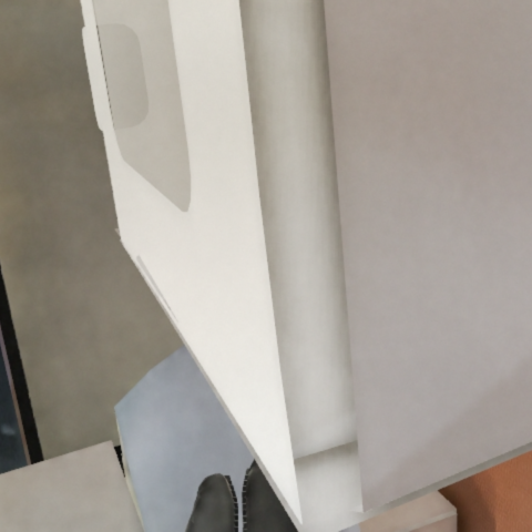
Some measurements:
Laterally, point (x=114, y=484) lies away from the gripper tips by 0.045 m left.
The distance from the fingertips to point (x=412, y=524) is 0.125 m.
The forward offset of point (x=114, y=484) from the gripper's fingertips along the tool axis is 0.094 m.
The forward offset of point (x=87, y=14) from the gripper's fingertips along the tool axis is 0.092 m.
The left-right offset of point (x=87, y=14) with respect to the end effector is 0.032 m left.
